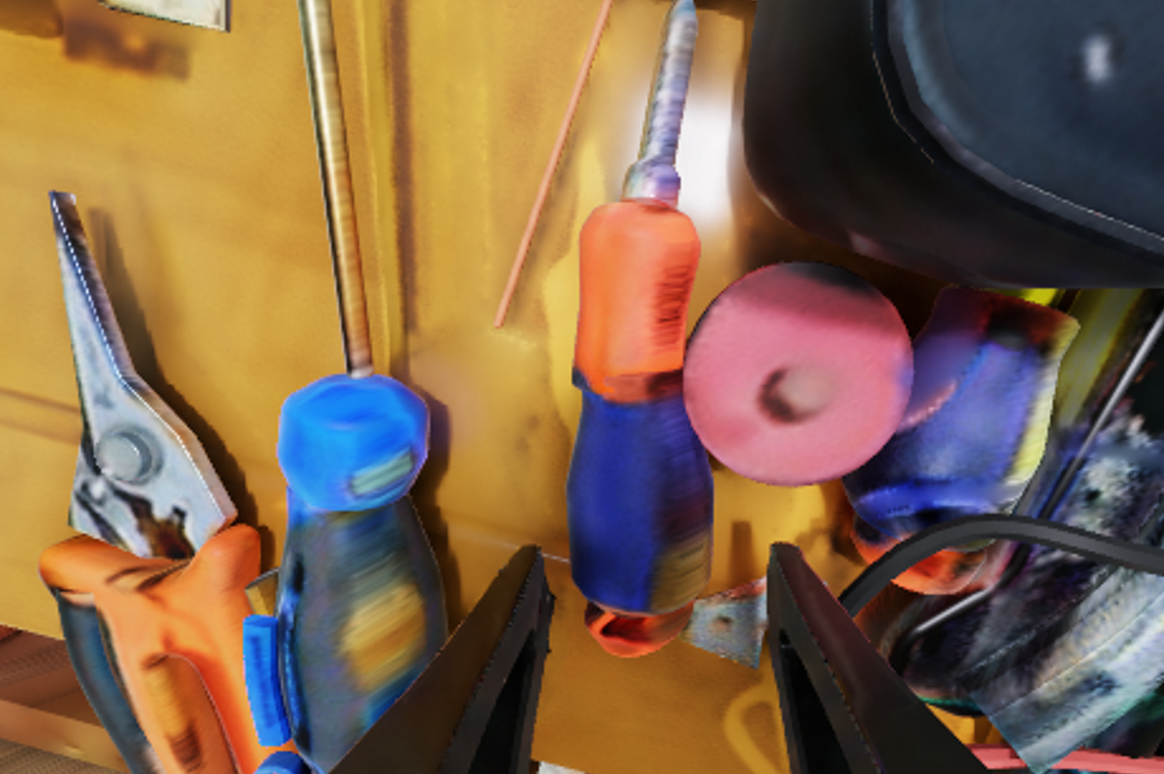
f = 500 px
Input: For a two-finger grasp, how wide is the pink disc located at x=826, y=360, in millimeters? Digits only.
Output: 44
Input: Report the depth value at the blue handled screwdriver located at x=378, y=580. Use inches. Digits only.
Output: 4.0
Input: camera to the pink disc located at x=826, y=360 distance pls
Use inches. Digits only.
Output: 3.7
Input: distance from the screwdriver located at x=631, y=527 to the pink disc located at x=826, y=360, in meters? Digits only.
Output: 0.048
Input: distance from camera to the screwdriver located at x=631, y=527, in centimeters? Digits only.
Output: 9.5
